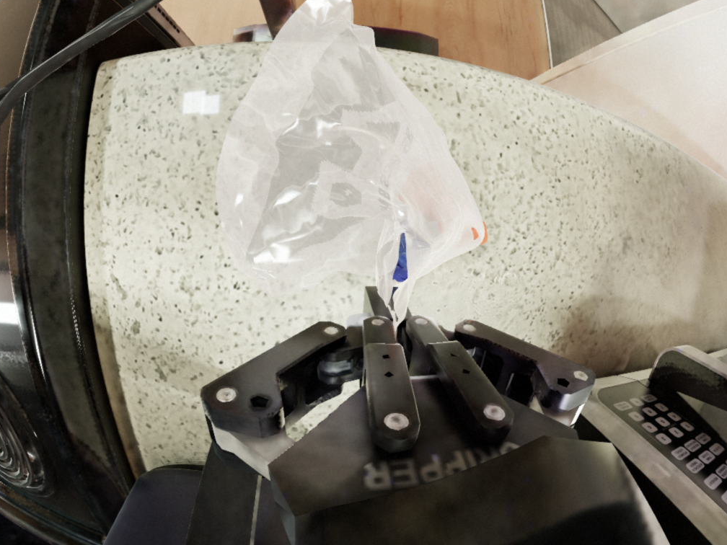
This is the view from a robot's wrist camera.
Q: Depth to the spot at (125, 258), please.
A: around 189 millimeters
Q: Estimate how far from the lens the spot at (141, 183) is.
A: around 181 millimeters
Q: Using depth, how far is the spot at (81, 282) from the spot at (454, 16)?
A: around 1341 millimeters
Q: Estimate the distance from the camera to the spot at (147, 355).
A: around 205 millimeters
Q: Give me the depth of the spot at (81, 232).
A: around 182 millimeters
